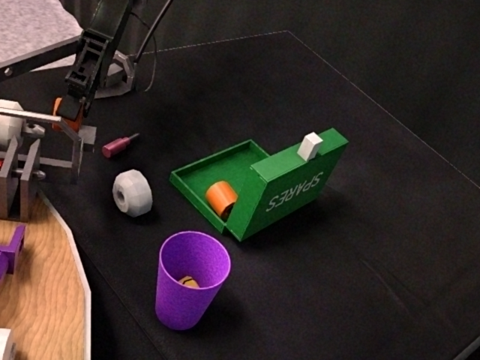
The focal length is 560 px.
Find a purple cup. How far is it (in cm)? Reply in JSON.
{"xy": [207, 262], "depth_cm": 52.8}
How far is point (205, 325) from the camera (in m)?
0.541
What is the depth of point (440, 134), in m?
1.147
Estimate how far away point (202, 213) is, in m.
0.640
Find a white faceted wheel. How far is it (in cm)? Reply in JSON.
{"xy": [129, 190], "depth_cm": 58.4}
